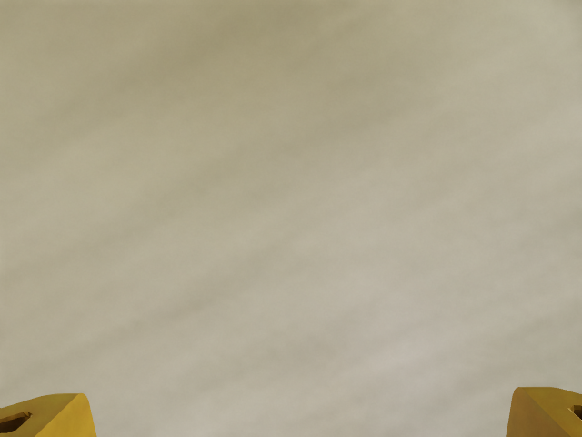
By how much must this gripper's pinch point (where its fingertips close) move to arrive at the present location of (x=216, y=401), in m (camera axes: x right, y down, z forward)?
(-0.029, 0.041, 0.151)

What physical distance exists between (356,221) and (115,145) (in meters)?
0.079

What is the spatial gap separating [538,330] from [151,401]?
14.9 centimetres

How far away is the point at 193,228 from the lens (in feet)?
0.670

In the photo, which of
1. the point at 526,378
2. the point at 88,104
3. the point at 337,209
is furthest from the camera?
the point at 526,378

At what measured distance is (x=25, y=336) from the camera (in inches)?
8.71

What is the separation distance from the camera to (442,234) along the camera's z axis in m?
0.215

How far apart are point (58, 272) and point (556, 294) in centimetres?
17.5

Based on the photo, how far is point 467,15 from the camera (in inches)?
6.89

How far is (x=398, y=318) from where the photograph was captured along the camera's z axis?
233 mm

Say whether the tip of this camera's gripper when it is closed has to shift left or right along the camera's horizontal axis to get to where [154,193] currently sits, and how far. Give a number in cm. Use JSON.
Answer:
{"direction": "left", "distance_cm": 4.2}

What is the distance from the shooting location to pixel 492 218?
8.39 inches

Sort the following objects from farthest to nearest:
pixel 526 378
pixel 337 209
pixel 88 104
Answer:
pixel 526 378 > pixel 337 209 > pixel 88 104

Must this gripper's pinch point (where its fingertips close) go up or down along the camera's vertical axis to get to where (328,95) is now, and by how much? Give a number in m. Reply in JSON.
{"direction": "up", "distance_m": 0.065}

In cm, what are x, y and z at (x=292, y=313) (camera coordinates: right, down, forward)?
(0.0, 3.4, 22.7)

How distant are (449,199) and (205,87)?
0.281 ft

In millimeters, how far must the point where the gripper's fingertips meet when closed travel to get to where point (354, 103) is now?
111

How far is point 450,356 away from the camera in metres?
0.247

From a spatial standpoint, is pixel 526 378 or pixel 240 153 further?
pixel 526 378

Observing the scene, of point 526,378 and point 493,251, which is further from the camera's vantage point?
point 526,378

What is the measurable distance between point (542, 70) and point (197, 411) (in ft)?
0.567

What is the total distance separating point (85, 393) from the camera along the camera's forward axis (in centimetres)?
23.9

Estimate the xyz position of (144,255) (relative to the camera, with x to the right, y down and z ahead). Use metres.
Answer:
(-0.047, 0.012, 0.208)

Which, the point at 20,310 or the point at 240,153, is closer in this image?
the point at 240,153

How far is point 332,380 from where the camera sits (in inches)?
9.75

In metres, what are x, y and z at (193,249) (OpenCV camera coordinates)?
(-0.032, 0.010, 0.208)
